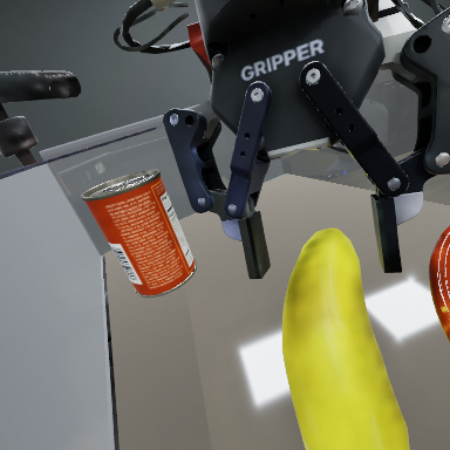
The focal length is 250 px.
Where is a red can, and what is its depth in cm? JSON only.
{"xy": [150, 265], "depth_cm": 17.6}
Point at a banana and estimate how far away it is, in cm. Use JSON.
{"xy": [327, 384], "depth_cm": 7.6}
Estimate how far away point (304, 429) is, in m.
0.073
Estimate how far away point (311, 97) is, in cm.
10.5
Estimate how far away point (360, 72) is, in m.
0.102
